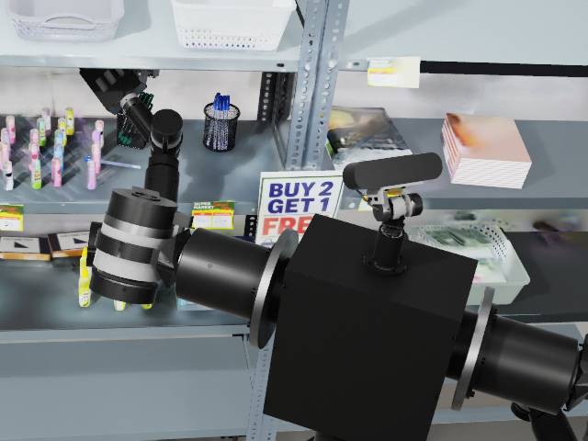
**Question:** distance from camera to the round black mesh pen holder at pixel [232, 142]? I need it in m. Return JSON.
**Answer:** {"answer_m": 2.71}

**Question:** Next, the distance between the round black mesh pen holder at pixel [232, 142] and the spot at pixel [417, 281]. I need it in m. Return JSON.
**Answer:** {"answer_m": 1.11}

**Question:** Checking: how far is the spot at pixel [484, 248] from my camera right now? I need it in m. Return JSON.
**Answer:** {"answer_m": 3.08}

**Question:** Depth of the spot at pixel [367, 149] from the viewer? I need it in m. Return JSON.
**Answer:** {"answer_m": 2.65}

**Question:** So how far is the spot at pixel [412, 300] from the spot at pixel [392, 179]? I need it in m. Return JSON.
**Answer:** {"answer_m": 0.20}

